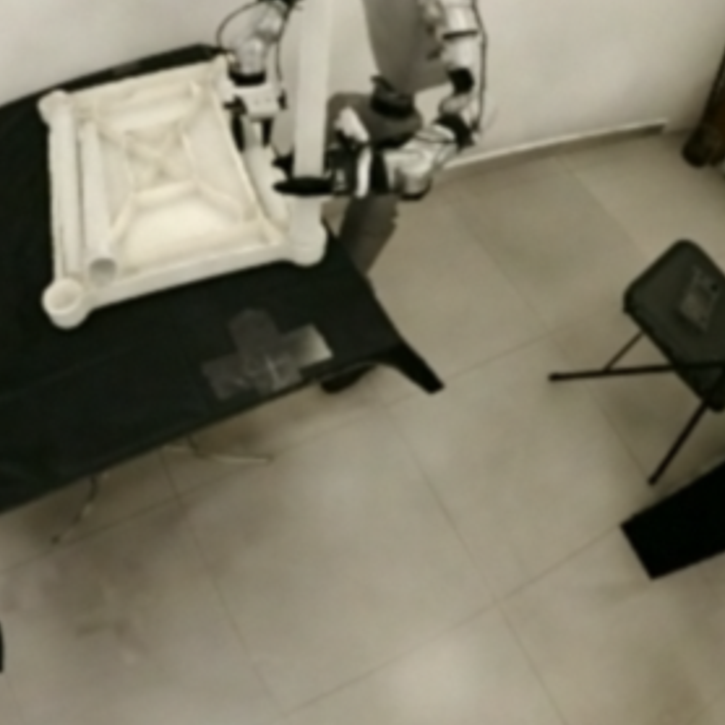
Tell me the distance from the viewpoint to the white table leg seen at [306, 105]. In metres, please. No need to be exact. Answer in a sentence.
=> It's roughly 0.7 m from the lens.
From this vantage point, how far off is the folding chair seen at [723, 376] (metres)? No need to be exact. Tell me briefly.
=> Around 1.2 m.
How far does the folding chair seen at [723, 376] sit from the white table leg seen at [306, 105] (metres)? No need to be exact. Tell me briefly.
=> Just about 1.1 m.
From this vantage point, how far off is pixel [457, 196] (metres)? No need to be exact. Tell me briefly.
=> 2.1 m or so.
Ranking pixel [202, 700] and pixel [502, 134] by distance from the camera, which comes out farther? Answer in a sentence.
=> Pixel [502, 134] is further away.
